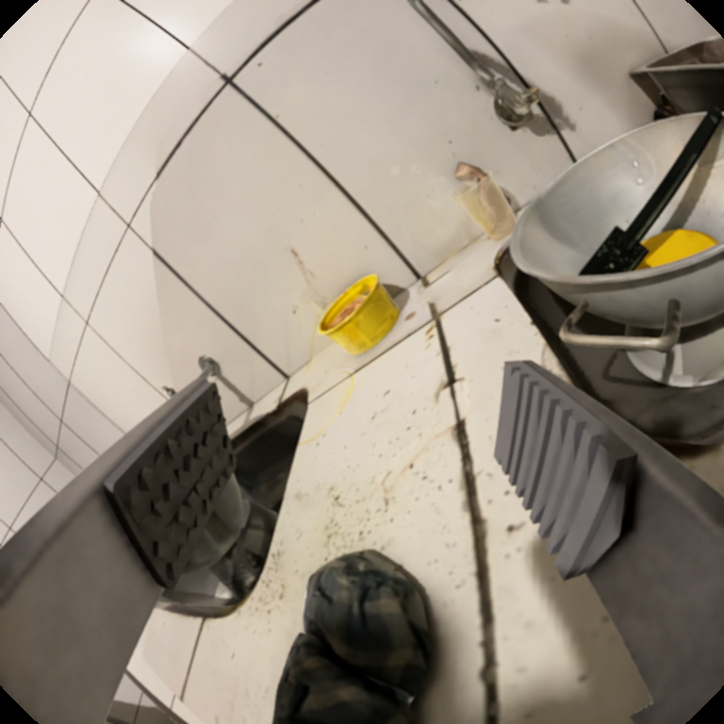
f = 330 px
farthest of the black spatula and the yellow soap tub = The yellow soap tub.
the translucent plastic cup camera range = 37 centimeters.
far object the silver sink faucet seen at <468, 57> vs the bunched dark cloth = The silver sink faucet.
